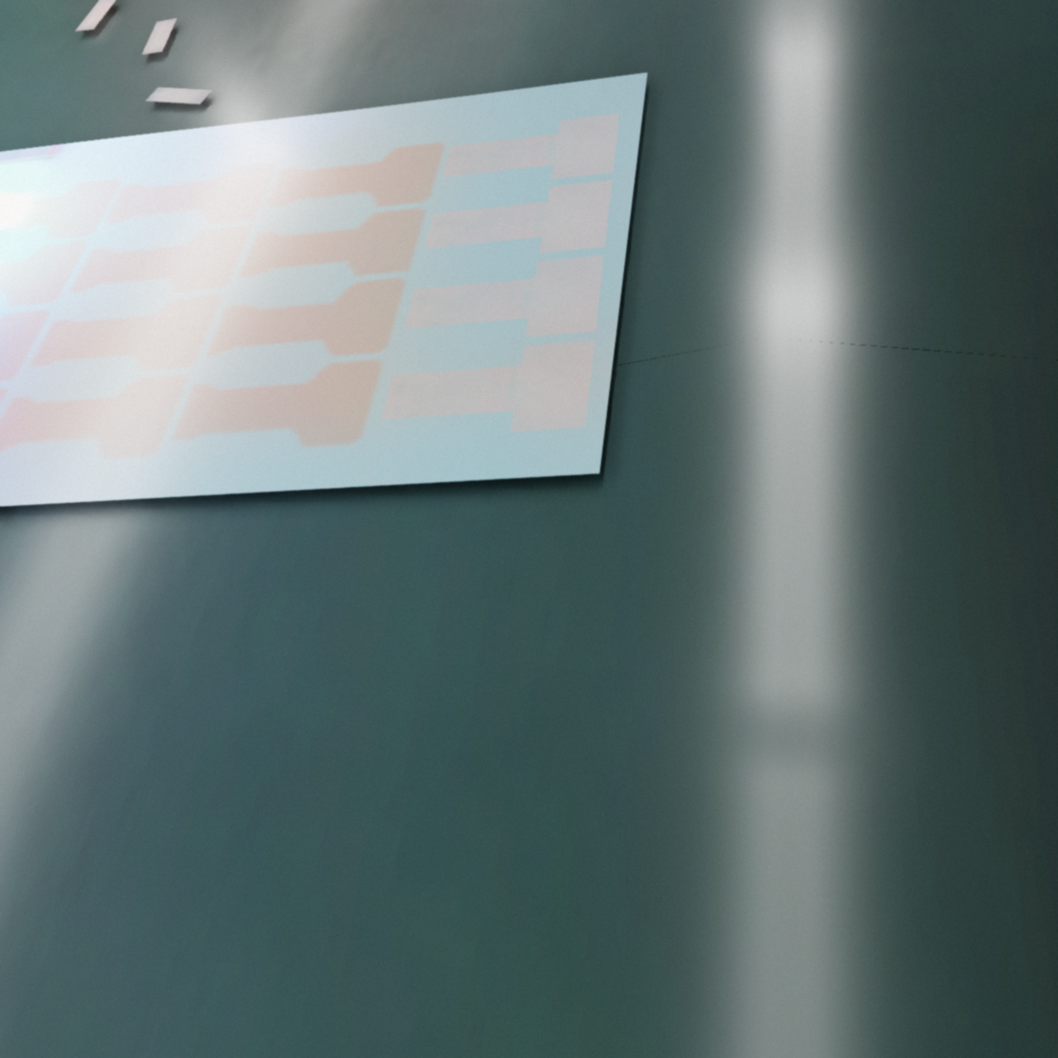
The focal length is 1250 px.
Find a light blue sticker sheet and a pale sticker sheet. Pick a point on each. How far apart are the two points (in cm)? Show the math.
Light blue sticker sheet: at (290, 273), depth ≈ 20.6 cm
Pale sticker sheet: at (574, 224), depth ≈ 19.9 cm
Gap across the image ≈ 4.7 cm
Depth gap = 20.6 - 19.9 = 0.7 cm
Total distance = √(gap across the image² + depth gap²) = √(4.7² + 0.7²) = 4.8 cm
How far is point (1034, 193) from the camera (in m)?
0.185
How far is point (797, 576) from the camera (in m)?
0.150
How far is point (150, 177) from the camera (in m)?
0.235
